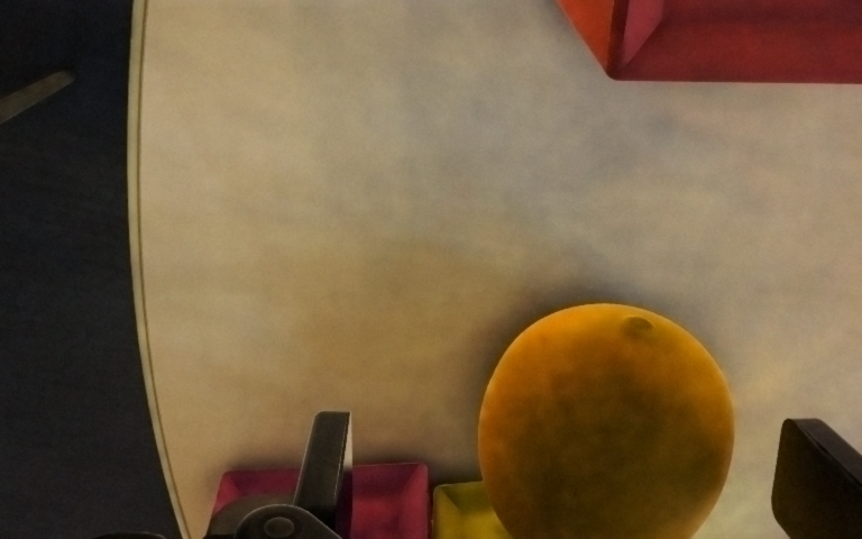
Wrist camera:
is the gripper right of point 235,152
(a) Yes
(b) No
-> a
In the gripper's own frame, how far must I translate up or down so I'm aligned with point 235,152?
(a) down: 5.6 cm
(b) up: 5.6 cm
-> b
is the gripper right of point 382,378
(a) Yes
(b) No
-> a
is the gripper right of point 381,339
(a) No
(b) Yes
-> b
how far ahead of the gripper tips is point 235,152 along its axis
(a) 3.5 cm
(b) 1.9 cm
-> b
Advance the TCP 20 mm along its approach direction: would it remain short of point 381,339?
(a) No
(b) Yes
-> b
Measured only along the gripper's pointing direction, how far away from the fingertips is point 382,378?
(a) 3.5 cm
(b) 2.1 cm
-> a
